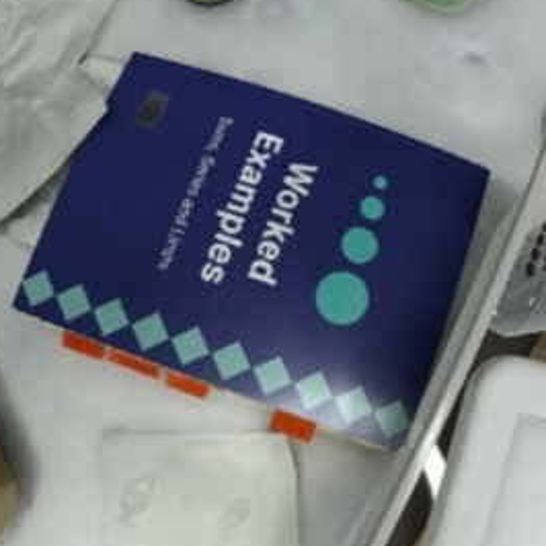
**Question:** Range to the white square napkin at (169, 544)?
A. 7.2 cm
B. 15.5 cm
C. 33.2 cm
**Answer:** C.

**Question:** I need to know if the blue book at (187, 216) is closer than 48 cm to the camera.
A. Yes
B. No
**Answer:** A.

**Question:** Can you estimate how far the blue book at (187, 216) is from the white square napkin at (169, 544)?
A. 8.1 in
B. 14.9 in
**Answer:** A.

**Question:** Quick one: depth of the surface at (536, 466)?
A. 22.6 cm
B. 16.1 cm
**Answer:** A.

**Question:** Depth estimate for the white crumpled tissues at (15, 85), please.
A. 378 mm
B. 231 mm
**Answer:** A.

